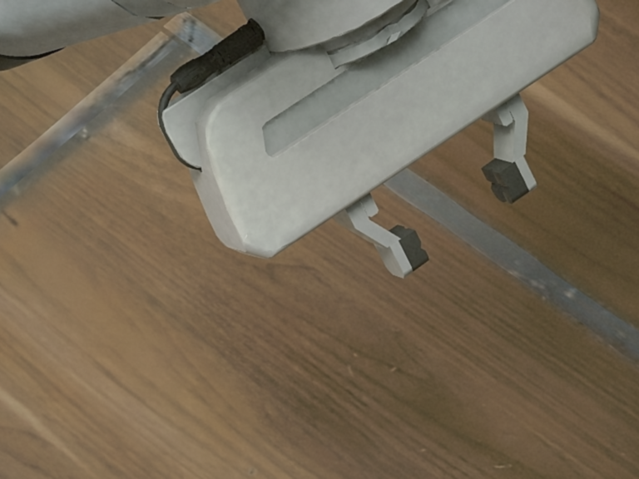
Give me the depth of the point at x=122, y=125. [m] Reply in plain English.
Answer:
1.89 metres from the camera.
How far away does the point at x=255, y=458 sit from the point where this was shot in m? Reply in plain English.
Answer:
The point at x=255, y=458 sits about 1.77 metres away.
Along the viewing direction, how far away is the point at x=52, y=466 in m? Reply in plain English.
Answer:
1.77 metres from the camera.
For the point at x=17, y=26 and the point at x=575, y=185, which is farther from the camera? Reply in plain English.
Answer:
It would be the point at x=575, y=185.
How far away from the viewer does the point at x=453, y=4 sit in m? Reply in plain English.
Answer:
About 1.49 metres.
